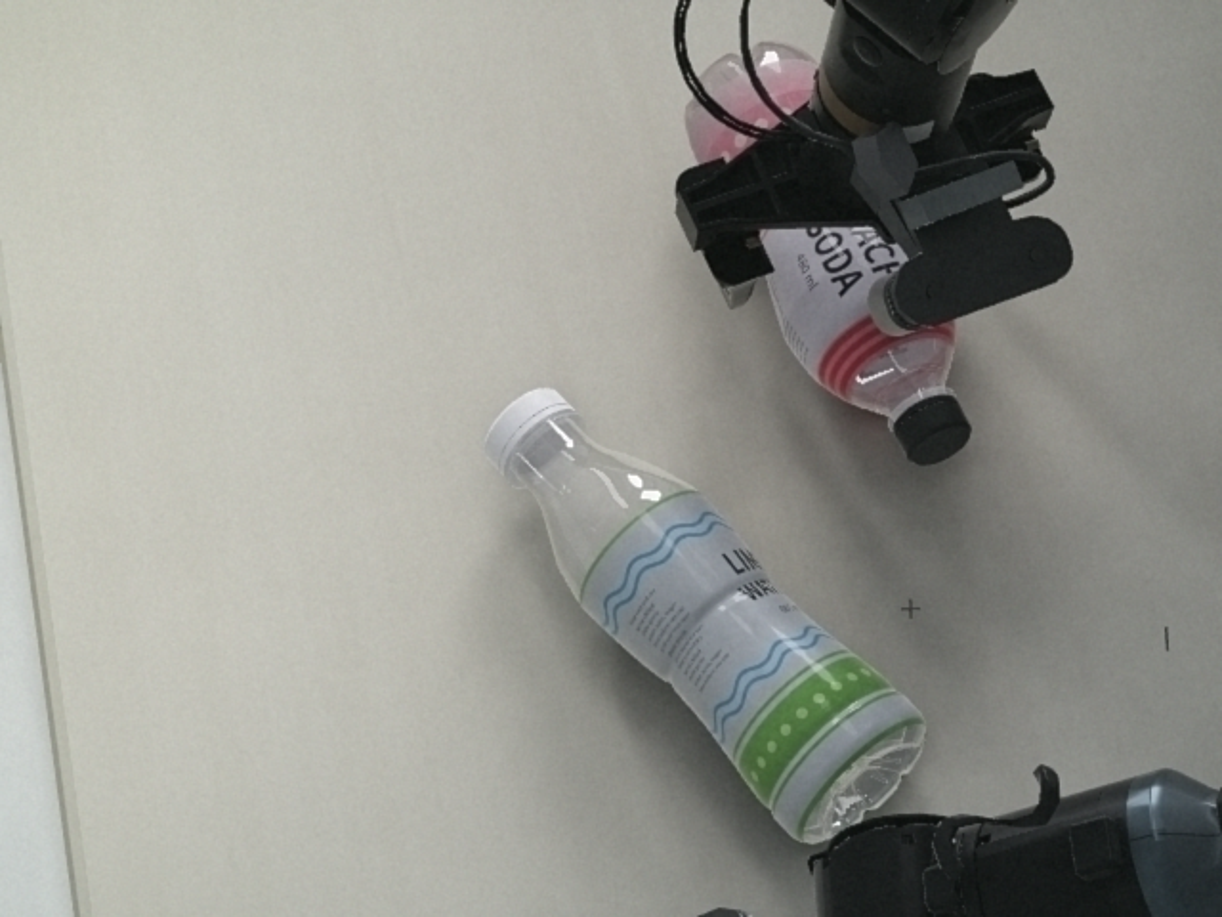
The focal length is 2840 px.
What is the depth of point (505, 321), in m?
1.291
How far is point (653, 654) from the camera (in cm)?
115.8
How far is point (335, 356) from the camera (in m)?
1.286
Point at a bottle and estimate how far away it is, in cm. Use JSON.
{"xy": [766, 656], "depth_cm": 113.1}
